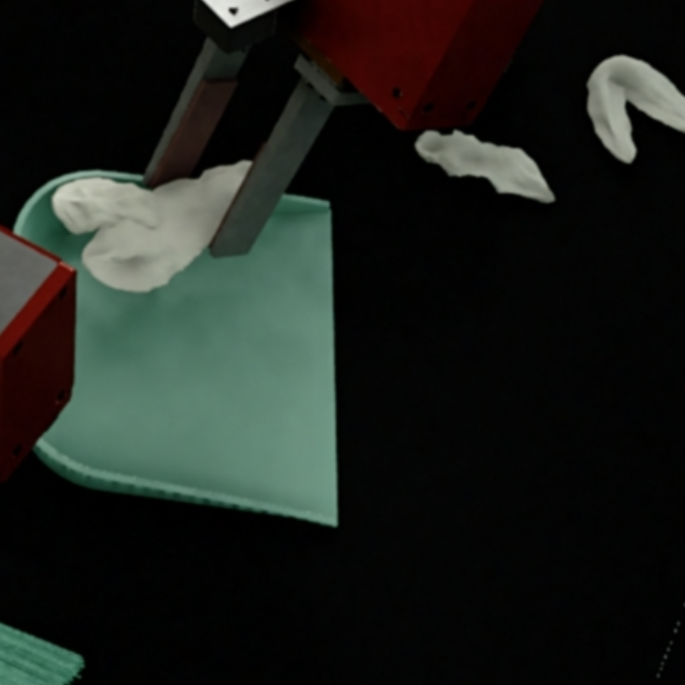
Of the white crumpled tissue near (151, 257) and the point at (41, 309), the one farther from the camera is the white crumpled tissue near (151, 257).
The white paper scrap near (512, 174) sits 1.43 m from the camera.
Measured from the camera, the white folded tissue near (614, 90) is 1.47 m away.
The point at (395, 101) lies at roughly 1.26 m from the camera.
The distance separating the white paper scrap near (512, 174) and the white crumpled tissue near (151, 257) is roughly 0.18 m.
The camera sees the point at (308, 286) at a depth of 1.40 m.
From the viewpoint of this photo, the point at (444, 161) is 1.44 m away.
